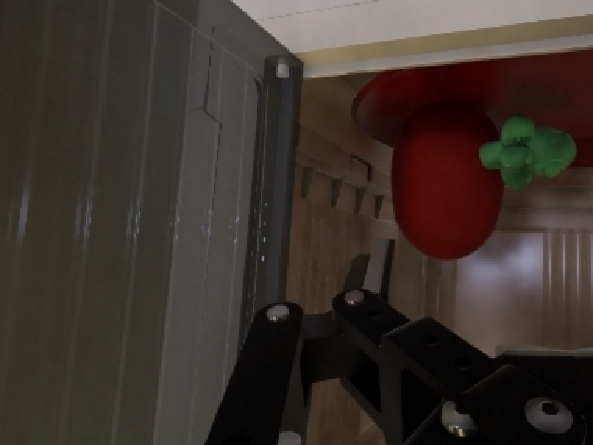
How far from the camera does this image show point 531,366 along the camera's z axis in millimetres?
81

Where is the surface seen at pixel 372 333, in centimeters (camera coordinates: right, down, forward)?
(1.9, 2.5, 9.8)

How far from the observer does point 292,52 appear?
150mm

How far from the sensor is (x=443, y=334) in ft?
0.279

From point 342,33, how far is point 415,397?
11.2 cm

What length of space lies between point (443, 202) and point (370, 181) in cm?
8.7

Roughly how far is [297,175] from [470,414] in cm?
19.3

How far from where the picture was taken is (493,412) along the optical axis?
0.063m

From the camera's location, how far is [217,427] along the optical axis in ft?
0.269

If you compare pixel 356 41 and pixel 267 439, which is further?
pixel 356 41

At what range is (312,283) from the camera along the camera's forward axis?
26.5 centimetres

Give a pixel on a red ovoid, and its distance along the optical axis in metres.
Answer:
(434, 170), 0.236 metres

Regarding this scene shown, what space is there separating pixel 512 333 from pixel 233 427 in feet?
1.097

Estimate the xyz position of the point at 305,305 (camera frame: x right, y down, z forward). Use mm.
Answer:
(10, 48, 256)

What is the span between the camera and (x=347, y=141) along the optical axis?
0.276 m

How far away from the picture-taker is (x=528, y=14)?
0.352 feet
